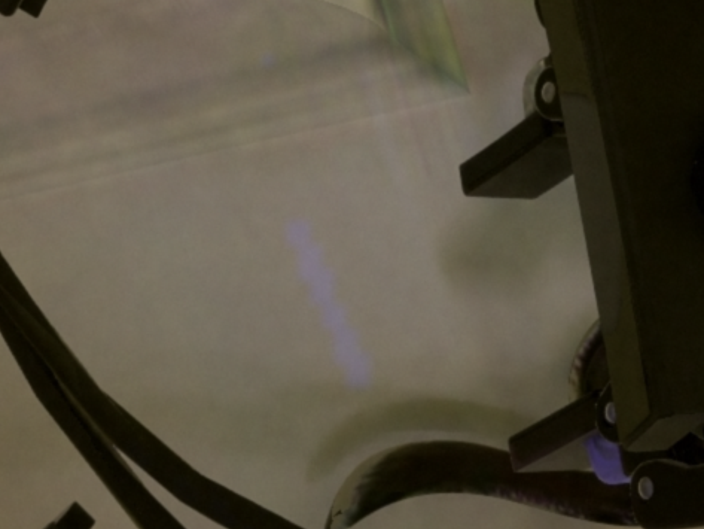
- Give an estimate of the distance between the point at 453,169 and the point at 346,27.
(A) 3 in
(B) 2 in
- (B) 2 in
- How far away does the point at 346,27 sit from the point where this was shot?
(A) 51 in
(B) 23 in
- (B) 23 in
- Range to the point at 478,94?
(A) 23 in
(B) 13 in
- (A) 23 in
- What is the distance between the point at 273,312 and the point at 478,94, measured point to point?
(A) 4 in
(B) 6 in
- (A) 4 in
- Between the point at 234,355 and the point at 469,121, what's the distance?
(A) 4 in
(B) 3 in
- (A) 4 in
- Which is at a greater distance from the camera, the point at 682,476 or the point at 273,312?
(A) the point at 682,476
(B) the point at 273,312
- (B) the point at 273,312
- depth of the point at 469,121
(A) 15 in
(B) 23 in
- (B) 23 in
